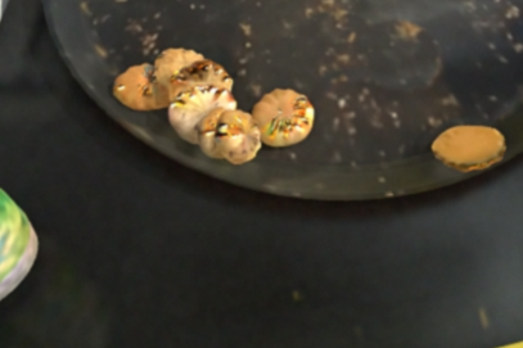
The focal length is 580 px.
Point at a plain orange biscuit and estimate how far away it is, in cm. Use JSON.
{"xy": [456, 141], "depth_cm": 35.4}
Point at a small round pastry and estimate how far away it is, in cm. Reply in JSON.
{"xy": [273, 114], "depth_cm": 36.0}
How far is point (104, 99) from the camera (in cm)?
36.1
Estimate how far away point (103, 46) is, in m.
0.40
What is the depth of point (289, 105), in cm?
36.4
